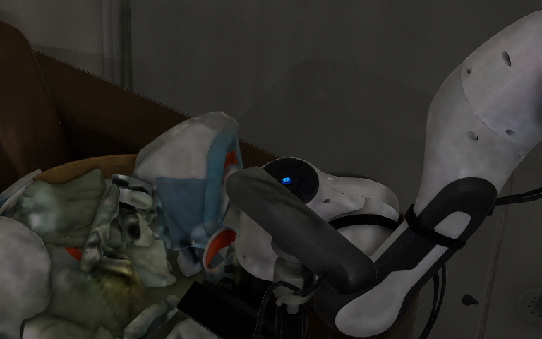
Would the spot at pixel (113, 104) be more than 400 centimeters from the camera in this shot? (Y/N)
N
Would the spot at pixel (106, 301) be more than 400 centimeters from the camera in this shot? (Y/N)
N
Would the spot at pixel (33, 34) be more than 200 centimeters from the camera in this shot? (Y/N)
Y
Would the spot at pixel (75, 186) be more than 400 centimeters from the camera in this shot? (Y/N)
N
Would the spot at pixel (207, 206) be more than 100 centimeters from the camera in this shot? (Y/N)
Y
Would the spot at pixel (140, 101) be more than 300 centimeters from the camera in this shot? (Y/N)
N
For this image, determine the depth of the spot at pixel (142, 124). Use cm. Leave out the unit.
226
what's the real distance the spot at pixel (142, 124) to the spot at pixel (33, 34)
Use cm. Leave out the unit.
32
